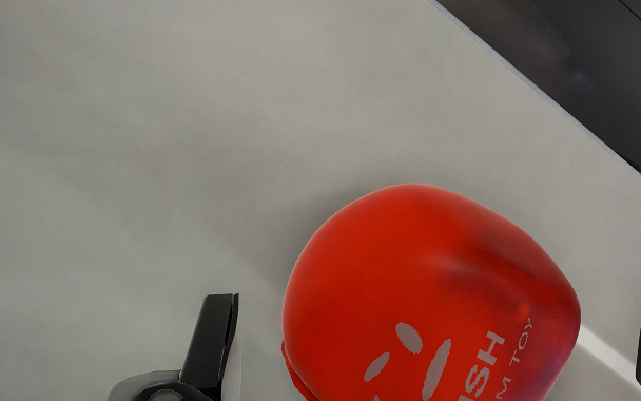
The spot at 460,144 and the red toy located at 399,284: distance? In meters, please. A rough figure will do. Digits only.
0.05
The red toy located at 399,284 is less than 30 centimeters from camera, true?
Yes
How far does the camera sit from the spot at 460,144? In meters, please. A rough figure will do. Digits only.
0.18
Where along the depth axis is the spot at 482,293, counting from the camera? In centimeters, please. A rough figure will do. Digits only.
13
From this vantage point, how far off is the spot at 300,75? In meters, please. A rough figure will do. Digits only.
0.17
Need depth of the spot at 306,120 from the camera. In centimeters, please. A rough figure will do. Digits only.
17
